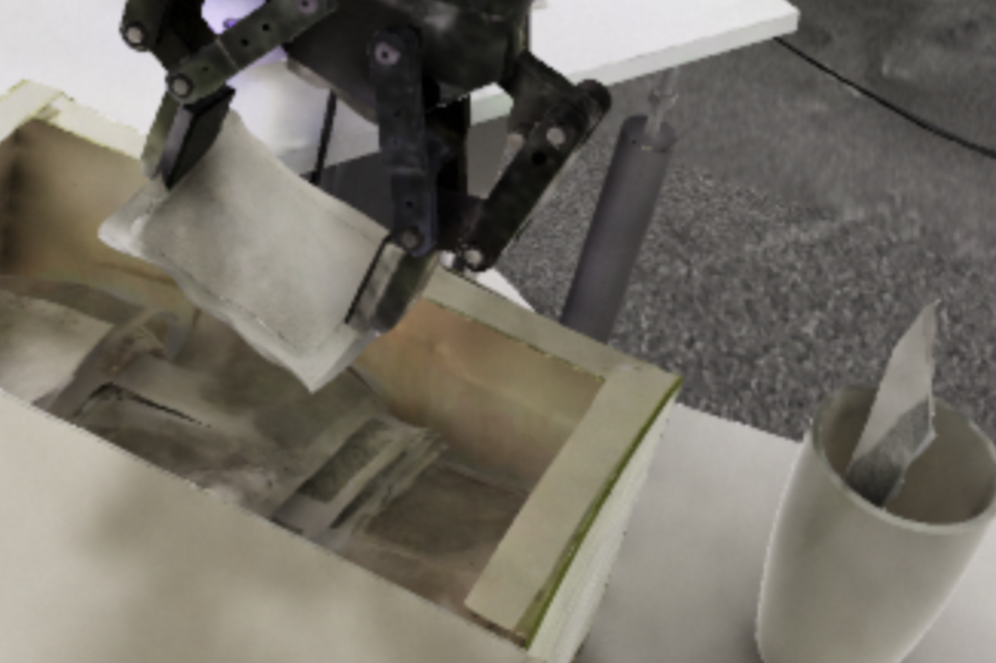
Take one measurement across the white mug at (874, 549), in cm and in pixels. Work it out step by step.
Physical size ≈ 6.6 cm
Endpoints: (779, 502), (955, 590)
Apparent size = √((955 - 779)² + (590 - 502)²) = 197 px
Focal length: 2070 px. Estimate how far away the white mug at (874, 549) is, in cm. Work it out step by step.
Distance from the camera = focal length · physical size / apparent size = 2070 · 6.6 / 197 = 69.4 cm
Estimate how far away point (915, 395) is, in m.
0.681
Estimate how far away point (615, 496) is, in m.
0.633
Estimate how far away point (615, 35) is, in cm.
135.2
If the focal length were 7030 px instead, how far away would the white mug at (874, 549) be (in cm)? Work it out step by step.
Distance from the camera = focal length · physical size / apparent size = 7030 · 6.6 / 197 = 235.5 cm
